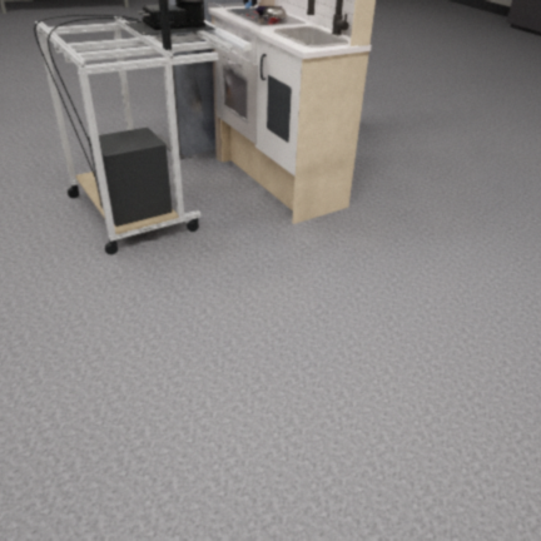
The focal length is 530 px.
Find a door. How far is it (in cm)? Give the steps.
Pixel: (271, 112)
Edges: (278, 162), (279, 47)
Size in pixels = sqrt((279 - 278)^2 + (162 - 47)^2) = 115 px
Physical size: about 40.7 cm
Depth = focal length * physical size / size in pixels = 530 * 40.7 / 115 = 187.6 cm
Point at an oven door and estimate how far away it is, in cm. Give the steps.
Pixel: (234, 105)
Edges: (236, 52), (236, 129)
Size in pixels = 129 - 52 = 77 px
Physical size: about 30.6 cm
Depth = focal length * physical size / size in pixels = 530 * 30.6 / 77 = 210.6 cm
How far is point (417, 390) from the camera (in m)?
1.435
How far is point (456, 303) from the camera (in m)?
1.745
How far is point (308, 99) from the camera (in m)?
1.789
